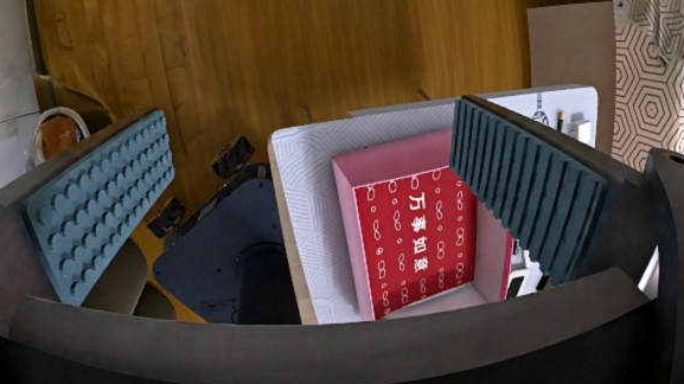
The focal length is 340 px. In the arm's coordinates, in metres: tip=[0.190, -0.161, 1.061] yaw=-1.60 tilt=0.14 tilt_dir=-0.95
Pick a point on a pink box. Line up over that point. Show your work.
Pink box: pixel (351, 170)
Where the gripper would land: (273, 67)
Offset right in the image ≈ 0.069 m
Offset up in the image ≈ -0.097 m
Image right, in the arm's axes = (cos(yaw), sin(yaw)) = (cos(-1.60), sin(-1.60)) = (-0.029, -1.000)
Image up, in the arm's axes = (-sin(yaw), cos(yaw)) = (1.000, -0.029)
Move = offset right × image right + offset up × image up = 0.069 × (-0.029, -1.000) + (-0.097) × (1.000, -0.029) = (-0.099, -0.066) m
Target = tip + move = (0.190, -0.161) + (-0.099, -0.066) = (0.091, -0.227) m
Distance to move = √((-0.099)² + (-0.066)²) = 0.119 m
Lined up to begin with (within 0.02 m)? 0.119 ≥ 0.02, so no
